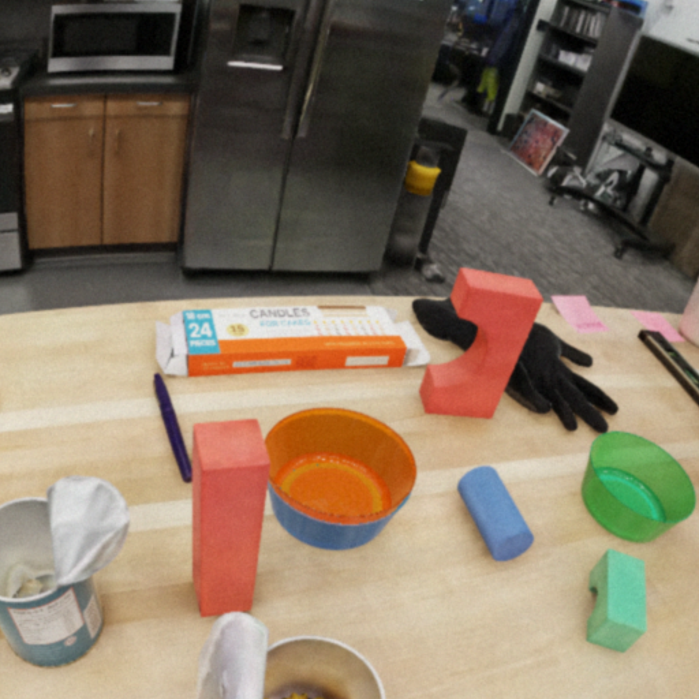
Q: i need the depth for the metal can @ <70, 533>
Use millimetres. Digits only.
A: 314
Q: How far back from the lens is pixel <124, 590> (millimetres)? Digits only.
A: 395
Q: which is nearer, pixel <303, 341> or pixel <546, 651>
A: pixel <546, 651>
